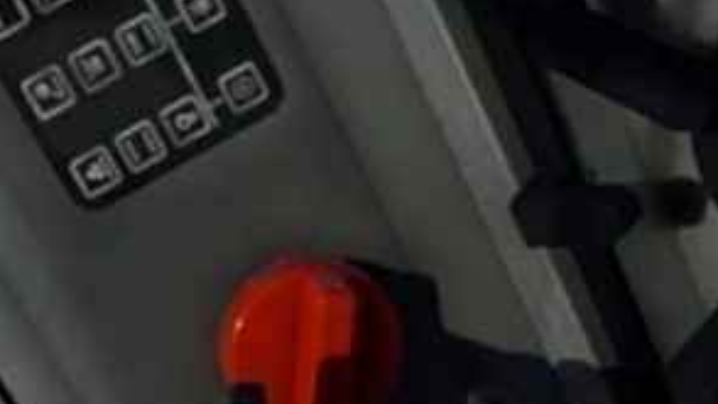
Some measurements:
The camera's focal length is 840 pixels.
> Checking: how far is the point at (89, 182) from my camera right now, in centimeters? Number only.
18.8
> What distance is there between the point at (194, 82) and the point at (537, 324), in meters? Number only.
0.096
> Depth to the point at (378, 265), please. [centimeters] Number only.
21.3
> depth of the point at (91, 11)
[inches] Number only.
7.2
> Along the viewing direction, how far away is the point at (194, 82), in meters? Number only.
0.192
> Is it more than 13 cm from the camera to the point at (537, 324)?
yes
